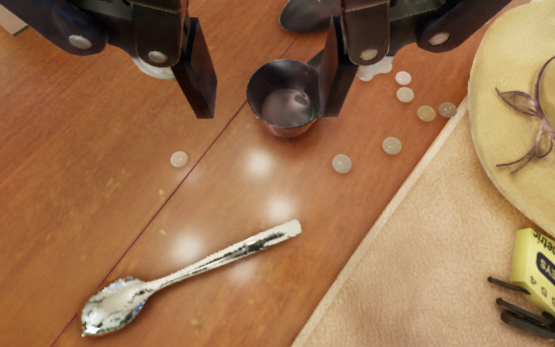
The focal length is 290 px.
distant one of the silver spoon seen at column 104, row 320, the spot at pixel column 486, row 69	the spot at pixel column 486, row 69
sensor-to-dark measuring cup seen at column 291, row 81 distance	13.2 inches
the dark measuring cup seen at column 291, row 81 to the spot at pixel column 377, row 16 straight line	11.0 inches
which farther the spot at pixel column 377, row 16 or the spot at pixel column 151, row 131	the spot at pixel column 151, row 131
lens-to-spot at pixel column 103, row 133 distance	13.3 inches
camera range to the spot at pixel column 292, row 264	11.4 inches
